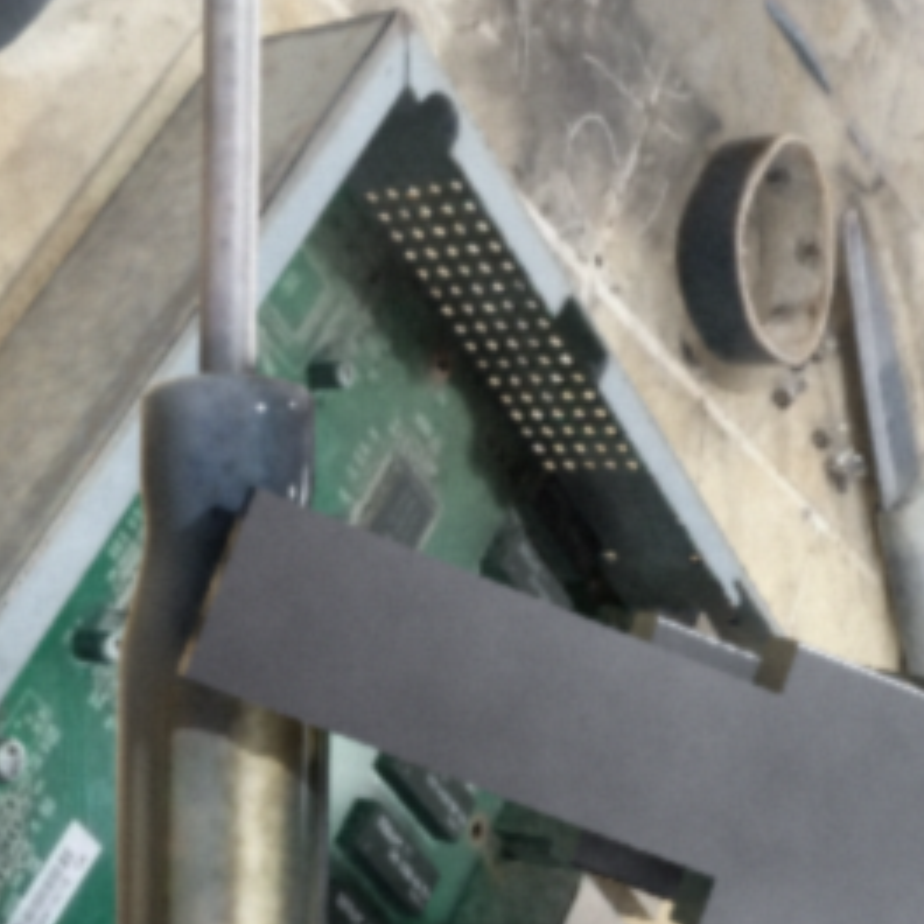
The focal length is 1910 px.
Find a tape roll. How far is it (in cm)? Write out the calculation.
Location: (722, 215)
Endpoints: (756, 136), (756, 366)
Size in the image = 366 − 136 = 230 px
Actual size ≈ 5.5 cm
Distance = focal length × actual size ÷ size in the image = 1910 × 5.5 ÷ 230 = 45.7 cm
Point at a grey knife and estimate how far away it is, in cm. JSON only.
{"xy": [918, 589], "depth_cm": 52.2}
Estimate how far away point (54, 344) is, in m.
0.300
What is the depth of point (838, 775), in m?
0.168
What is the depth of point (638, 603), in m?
0.426
